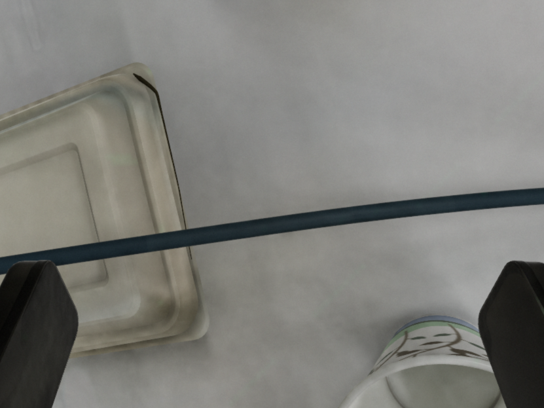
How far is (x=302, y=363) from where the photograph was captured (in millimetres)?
290

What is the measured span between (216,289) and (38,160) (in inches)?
5.10

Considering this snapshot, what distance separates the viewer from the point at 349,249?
0.914 feet

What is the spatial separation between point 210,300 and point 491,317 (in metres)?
0.230

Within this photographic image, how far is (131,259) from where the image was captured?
0.768ft

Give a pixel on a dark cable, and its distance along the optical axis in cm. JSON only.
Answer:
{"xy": [328, 216], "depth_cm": 20.2}

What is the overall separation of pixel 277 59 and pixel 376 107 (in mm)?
66

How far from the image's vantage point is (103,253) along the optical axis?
197mm

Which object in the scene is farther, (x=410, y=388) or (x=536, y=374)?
(x=410, y=388)

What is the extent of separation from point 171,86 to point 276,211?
0.351ft

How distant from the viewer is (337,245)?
280mm

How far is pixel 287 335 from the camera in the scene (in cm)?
29.2

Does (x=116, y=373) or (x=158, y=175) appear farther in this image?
(x=116, y=373)

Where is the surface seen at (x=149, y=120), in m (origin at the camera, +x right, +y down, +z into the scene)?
(-0.067, -0.045, 0.258)

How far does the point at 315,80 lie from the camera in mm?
280

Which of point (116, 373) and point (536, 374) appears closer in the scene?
point (536, 374)

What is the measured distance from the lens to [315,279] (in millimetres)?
285

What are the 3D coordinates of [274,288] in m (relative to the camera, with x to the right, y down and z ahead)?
(0.002, 0.052, 0.293)
